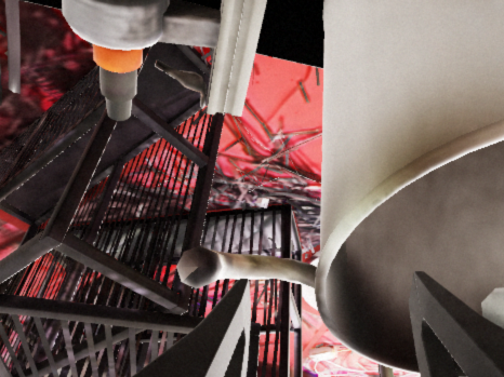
Q1. Is point (476, 226) less than 2.1 inches from the gripper's fingertips? Write 1 for yes and 0 for no.
A1. 0

Q2. Compute the lateral displacement of point (475, 214) from the center of the fingertips.
A2. right 3.3 inches

Q3. Question for the scene: gripper goes 2.8 inches ahead in its facing direction — is point (475, 214) still beyond it? Write 1 for yes and 0 for no.
A3. 1

